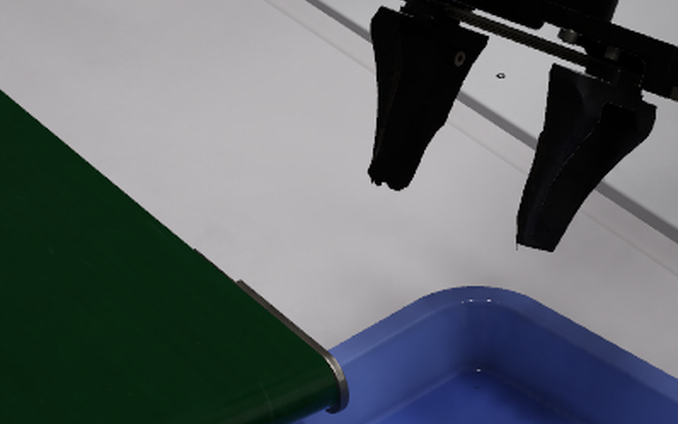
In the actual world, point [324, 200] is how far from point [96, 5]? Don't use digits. two hundred forty-one millimetres
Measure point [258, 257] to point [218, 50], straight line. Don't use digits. two hundred two millimetres
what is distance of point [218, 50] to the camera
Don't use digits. one thousand three hundred twenty-two millimetres
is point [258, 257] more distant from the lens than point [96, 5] nope
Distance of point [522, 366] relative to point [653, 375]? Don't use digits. sixty-six millimetres
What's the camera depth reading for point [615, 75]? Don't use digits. nine hundred seven millimetres
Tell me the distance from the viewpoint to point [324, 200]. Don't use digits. one thousand one hundred ninety-five millimetres
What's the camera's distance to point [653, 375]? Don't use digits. one thousand fifteen millimetres
